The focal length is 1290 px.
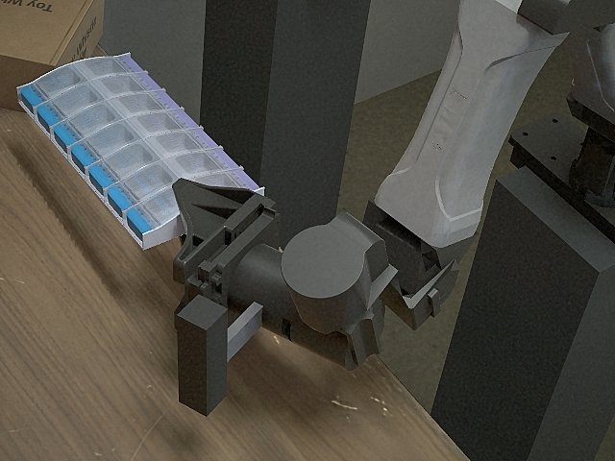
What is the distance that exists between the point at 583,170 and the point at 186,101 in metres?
1.255

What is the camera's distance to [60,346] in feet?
3.391

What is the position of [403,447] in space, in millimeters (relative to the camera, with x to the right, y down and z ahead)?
(74, 168, 998)

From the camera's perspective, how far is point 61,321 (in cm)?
105.2

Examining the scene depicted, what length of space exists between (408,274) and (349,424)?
0.478ft

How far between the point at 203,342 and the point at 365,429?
0.188m

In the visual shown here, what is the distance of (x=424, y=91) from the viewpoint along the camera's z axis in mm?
2699

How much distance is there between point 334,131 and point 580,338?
1.760 ft

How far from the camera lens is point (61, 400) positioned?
997mm

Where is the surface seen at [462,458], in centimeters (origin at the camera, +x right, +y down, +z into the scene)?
(12.0, 17.6, 99.6)

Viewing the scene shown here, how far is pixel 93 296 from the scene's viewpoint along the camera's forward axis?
3.523 feet

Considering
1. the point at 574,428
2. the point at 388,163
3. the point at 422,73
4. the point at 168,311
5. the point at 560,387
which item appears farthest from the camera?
the point at 422,73

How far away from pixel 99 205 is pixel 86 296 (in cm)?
10.9

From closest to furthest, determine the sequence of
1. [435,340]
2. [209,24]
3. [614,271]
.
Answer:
1. [614,271]
2. [209,24]
3. [435,340]

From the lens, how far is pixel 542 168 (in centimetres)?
122.5

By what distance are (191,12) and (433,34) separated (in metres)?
0.652

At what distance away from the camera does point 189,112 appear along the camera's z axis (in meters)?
2.356

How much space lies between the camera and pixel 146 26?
2.159 metres

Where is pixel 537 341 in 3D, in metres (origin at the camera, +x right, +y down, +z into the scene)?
(0.226, 0.109, 1.270)

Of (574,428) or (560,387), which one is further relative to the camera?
(574,428)

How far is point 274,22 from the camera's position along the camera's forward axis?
1.458 meters

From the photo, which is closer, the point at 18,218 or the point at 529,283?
the point at 18,218

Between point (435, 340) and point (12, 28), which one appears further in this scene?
point (435, 340)
